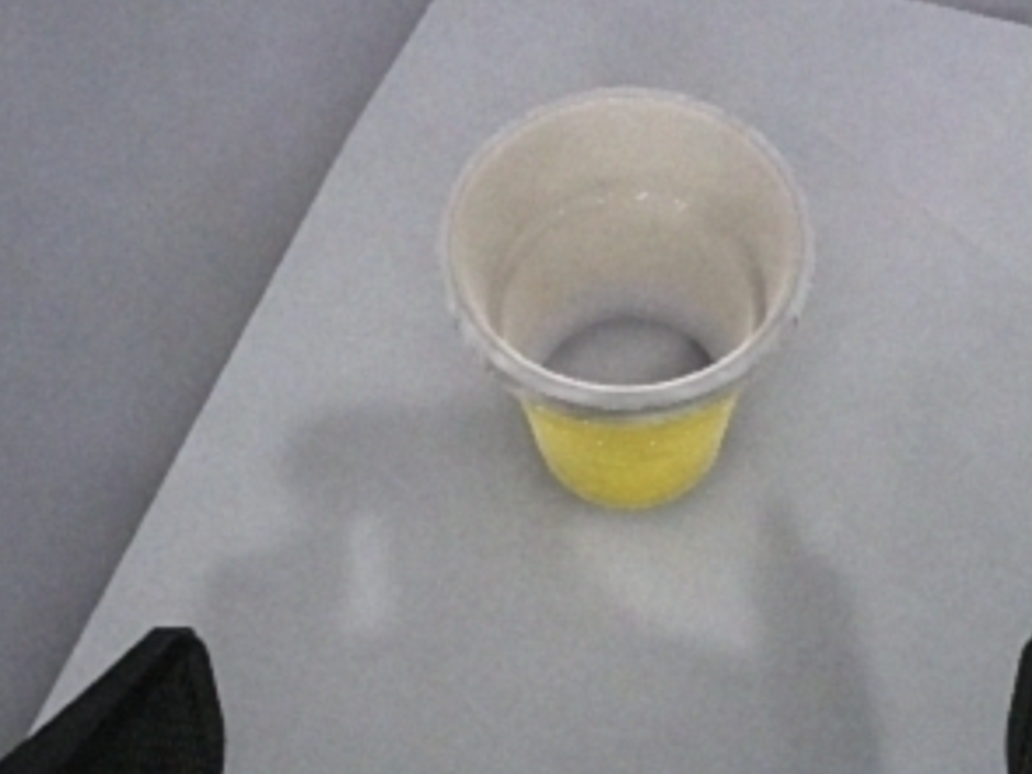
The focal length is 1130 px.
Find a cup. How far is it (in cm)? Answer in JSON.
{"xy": [687, 222], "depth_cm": 25.5}
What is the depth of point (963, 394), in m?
0.298
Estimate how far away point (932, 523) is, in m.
0.283
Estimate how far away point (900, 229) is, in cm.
32.1
